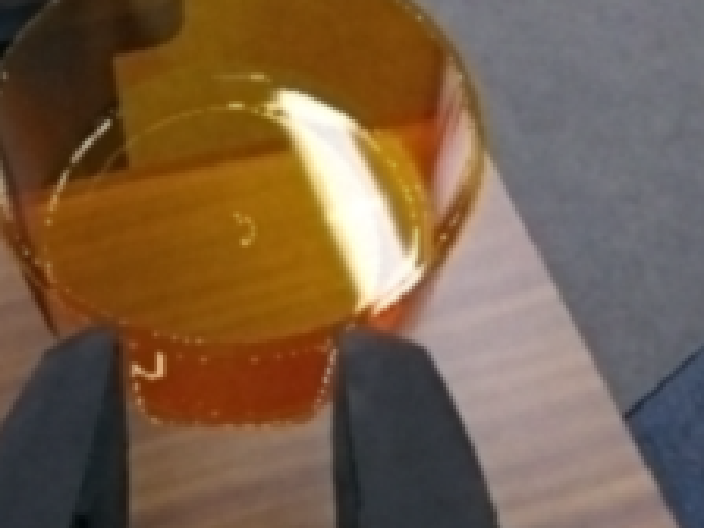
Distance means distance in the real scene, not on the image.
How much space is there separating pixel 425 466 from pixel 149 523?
0.073 metres

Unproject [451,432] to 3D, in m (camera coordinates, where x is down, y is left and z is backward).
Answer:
(0.021, -0.012, -0.143)

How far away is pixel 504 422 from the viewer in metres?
0.206

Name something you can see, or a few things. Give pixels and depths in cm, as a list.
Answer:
- clear orange pot [256, 177]: 21.6 cm

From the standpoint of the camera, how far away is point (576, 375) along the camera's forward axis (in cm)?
21.2

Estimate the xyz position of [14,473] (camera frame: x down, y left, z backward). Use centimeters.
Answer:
(2.5, 4.1, -13.1)

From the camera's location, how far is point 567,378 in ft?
0.694

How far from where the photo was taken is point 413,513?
13.1 centimetres

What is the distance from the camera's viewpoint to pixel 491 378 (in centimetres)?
21.0

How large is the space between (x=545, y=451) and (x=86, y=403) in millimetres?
94

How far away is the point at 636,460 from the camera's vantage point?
0.206m

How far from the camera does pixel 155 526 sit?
191 millimetres

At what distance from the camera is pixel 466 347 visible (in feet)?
0.697
